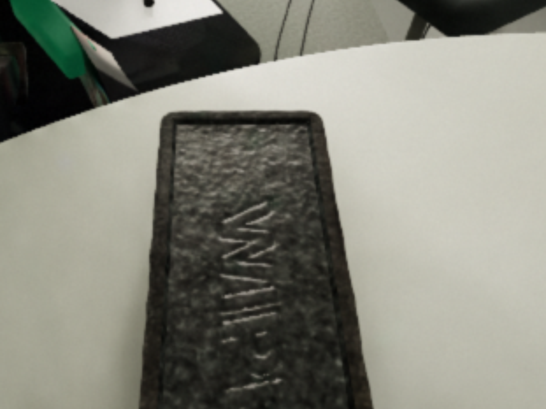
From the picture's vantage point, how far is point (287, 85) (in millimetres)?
205

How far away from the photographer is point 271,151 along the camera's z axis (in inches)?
5.72

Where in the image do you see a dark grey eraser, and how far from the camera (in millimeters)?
(248,248), 127 millimeters

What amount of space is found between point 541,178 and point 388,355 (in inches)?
3.50

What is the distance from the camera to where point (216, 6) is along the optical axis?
1.098ft

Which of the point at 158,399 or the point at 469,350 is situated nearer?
the point at 158,399

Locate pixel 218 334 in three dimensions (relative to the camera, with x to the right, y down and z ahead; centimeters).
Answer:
(-1.3, 2.9, 11.4)

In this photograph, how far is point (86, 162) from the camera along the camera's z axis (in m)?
0.17

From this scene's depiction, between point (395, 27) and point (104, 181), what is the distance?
187.9 cm

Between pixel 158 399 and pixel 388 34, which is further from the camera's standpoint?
pixel 388 34

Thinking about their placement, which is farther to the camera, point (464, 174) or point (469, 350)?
point (464, 174)

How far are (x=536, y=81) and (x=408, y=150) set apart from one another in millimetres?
68

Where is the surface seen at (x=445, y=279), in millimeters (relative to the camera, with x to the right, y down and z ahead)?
(51, 23, 163)

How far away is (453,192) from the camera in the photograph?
18.2 cm

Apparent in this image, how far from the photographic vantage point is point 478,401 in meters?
0.14

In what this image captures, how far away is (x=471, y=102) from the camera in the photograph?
0.682 ft

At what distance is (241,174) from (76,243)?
0.06 meters

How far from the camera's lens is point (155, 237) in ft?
0.41
